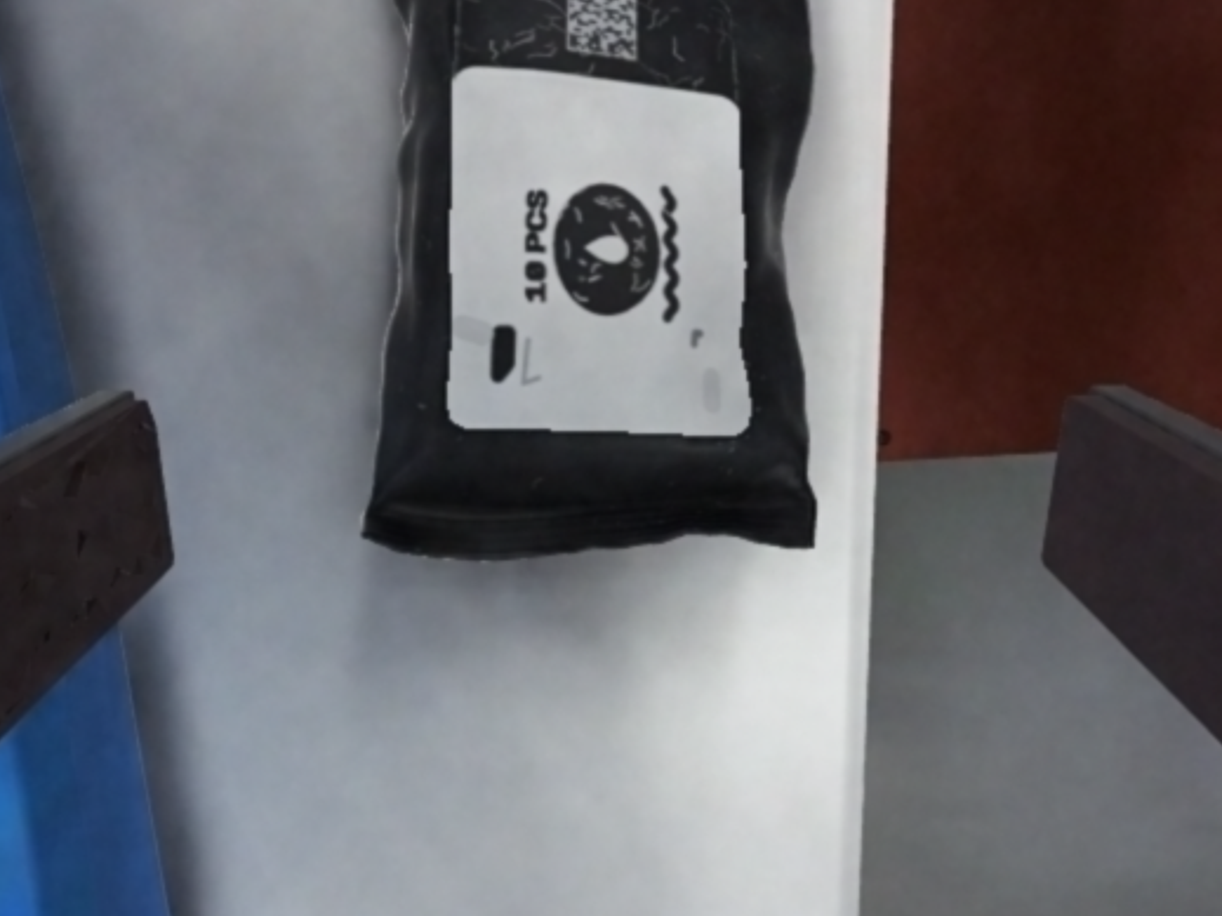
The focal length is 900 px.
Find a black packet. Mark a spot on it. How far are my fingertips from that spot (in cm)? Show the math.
Where the fingertips would meet: pixel (608, 481), depth ≈ 9.7 cm
Black packet: pixel (582, 427), depth ≈ 16.0 cm
Ahead = object depth − fingertip depth = 16.0 − 9.7 = 6.3 cm
Right of the fingertips ≈ -0.4 cm
Down from the fingertips ≈ -0.5 cm
Straight-line distance = √(ahead² + right² + down²) = √(6.3² + (-0.4)² + (-0.5)²) = 6.3 cm
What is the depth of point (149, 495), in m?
0.094
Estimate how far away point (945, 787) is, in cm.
96.9
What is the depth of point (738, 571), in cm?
19.8
